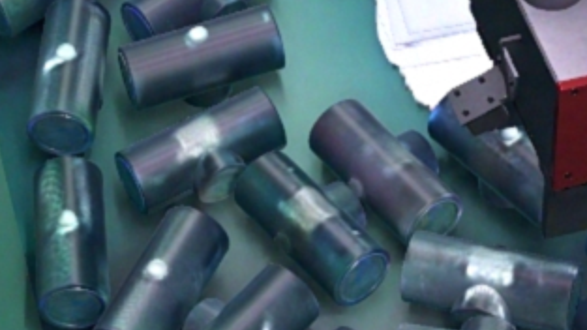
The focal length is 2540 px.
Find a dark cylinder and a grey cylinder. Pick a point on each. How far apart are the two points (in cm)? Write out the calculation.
Dark cylinder: at (83, 68), depth ≈ 175.5 cm
Grey cylinder: at (434, 257), depth ≈ 162.3 cm
Offset across the image ≈ 25.9 cm
Depth offset = 175.5 - 162.3 = 13.2 cm
Straight-line distance = sqrt(offset across the image^2 + depth offset^2) = sqrt(25.9^2 + 13.2^2) = 29.1 cm
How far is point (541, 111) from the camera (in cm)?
140.0
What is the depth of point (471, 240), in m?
1.639
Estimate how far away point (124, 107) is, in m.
1.796
